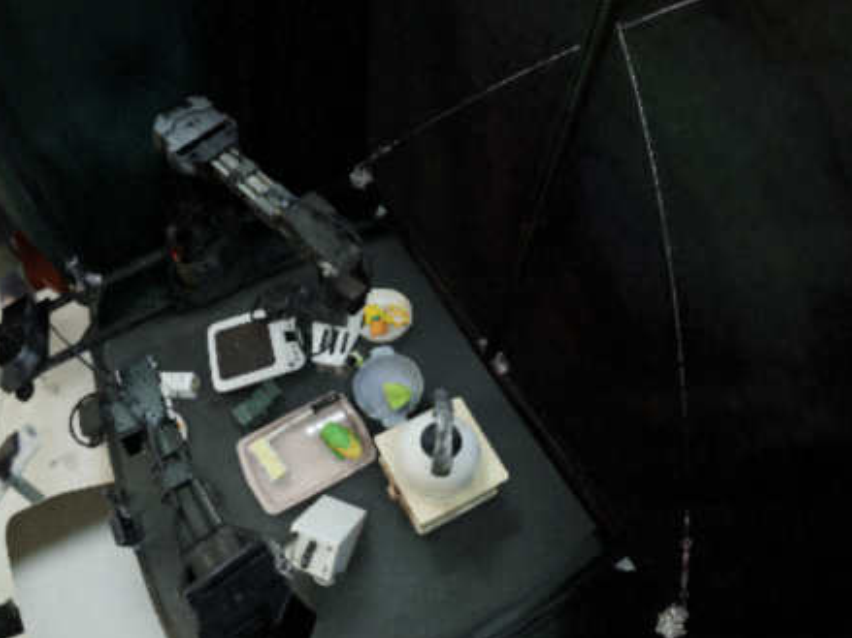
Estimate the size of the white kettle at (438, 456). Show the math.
Real span ≈ 11.9 cm
Edge pixels: (413, 419), (462, 490)
Span in the image = √((462 - 413)² + (490 - 419)²) = 86 px
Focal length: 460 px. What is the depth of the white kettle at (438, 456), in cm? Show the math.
Depth = focal length × real span / span in the image = 460 × 11.9 / 86 = 63.7 cm
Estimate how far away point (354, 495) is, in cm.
70.6
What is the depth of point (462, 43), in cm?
55.1
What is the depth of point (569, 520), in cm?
74.1
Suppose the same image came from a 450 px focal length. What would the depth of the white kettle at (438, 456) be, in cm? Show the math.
Depth = focal length × real span / span in the image = 450 × 11.9 / 86 = 62.3 cm
